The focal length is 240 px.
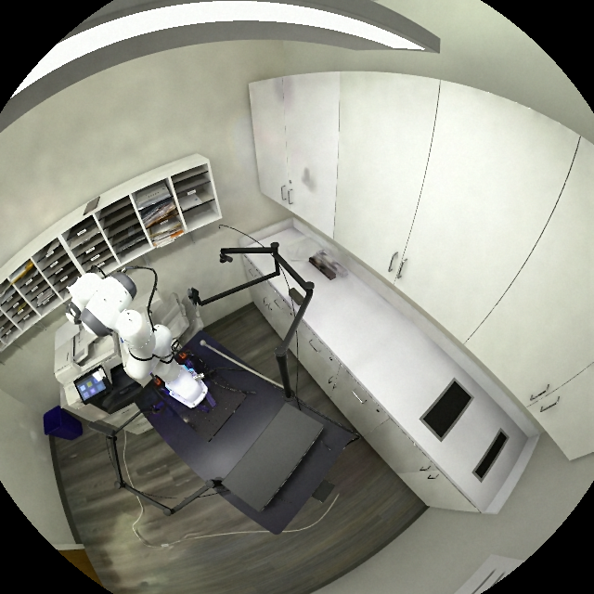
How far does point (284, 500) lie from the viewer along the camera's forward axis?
752mm

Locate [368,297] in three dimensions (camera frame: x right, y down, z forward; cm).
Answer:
(51.9, 0.3, 168.3)

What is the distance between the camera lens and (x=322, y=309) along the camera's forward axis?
1628 millimetres

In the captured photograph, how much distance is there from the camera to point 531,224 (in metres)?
0.434

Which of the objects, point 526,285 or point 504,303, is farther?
point 504,303

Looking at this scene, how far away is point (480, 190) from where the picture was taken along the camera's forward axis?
53.9cm

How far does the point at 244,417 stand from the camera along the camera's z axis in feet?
3.337

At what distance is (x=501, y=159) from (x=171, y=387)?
152.8 centimetres

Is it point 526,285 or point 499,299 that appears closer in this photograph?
point 526,285

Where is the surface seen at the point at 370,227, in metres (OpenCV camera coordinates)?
(0.344, -0.323, 1.056)

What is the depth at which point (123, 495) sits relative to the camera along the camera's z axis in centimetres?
129.2

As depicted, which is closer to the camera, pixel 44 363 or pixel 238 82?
pixel 238 82

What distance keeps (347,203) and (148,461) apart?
2631 mm

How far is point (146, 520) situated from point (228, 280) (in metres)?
2.528

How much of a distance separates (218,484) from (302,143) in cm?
169.5

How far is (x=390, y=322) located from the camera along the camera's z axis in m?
1.530

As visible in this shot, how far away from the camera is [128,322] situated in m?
0.589

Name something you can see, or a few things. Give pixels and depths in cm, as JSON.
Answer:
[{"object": "dark grey box", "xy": [254, 481], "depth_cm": 75.2}, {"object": "cupboard door", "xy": [308, 153], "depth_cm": 113.7}, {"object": "waste bin", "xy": [65, 421], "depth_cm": 142.6}]
